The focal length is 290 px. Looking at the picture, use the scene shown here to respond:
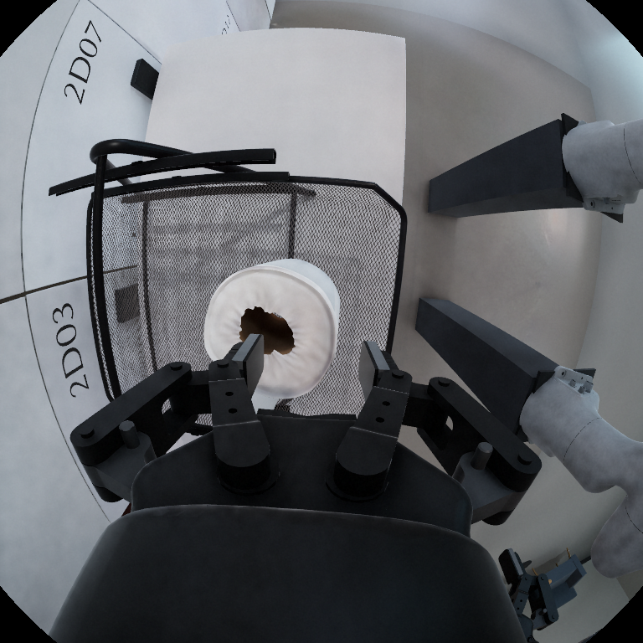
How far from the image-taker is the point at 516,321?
1.188 m

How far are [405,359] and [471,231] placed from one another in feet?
2.110

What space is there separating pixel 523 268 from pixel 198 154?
4.676 ft

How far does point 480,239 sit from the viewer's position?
3.574ft

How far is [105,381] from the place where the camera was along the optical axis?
286mm

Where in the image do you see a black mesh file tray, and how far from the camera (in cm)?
(400,259), 27.4 cm

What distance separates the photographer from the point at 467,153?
0.984 metres

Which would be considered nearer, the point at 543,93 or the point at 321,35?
the point at 321,35

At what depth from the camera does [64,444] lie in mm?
234

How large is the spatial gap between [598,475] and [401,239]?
45.7 centimetres

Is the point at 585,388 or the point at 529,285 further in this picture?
the point at 529,285

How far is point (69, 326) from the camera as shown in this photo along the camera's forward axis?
261mm

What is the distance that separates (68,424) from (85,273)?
19.7cm

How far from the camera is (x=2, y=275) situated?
15.0 centimetres

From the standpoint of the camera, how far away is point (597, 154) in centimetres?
24.8

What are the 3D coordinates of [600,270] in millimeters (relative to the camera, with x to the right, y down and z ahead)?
(1637, -297, 1094)

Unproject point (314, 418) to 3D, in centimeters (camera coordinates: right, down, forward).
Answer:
(-0.2, 3.0, 8.4)

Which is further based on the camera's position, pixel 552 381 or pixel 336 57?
pixel 552 381

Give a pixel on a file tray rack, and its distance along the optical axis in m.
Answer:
(191, 160), 0.158 m
